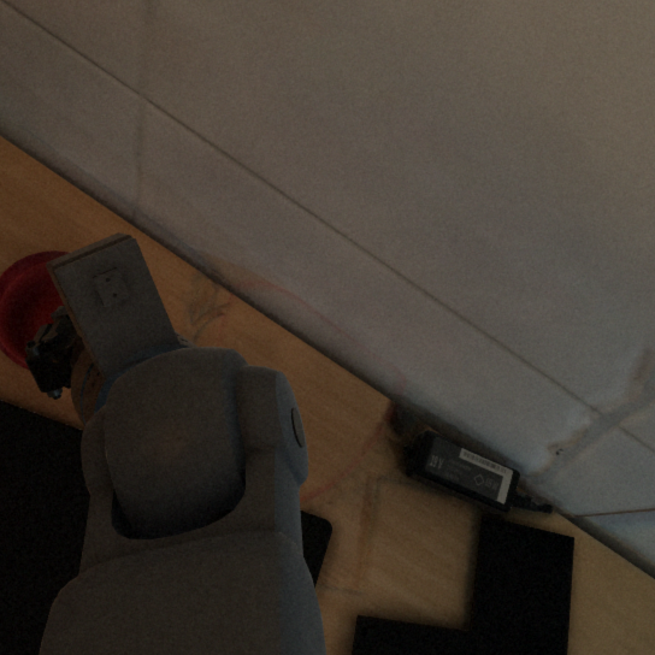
What distance is there between the black power adapter at (490, 491) and the spot at pixel (94, 525)?
Options: 195.4 centimetres | 96.8 centimetres | 47.9 centimetres | 23.7 centimetres
47.9 centimetres
So how far away from us is the spot at pixel (110, 582) in this picture?
Options: 30.1 centimetres | 49.7 centimetres | 18.2 centimetres | 82.2 centimetres
30.1 centimetres
From the camera, how far is the spot at pixel (335, 637)?
Options: 70.2 centimetres | 153.6 centimetres
70.2 centimetres
Distance between the spot at pixel (110, 582) and the spot at pixel (335, 637) please
Options: 202.6 centimetres | 95.1 centimetres | 431.6 centimetres | 44.6 centimetres
44.6 centimetres
Can you tell how far the black power adapter at (490, 491) is from the camera?
Options: 249.6 centimetres | 74.6 centimetres | 40.8 centimetres | 136.5 centimetres
74.6 centimetres
What's the camera depth reading for the spot at pixel (241, 401)?
Options: 53.1 centimetres | 23.6 centimetres | 35.4 centimetres | 79.5 centimetres
35.4 centimetres
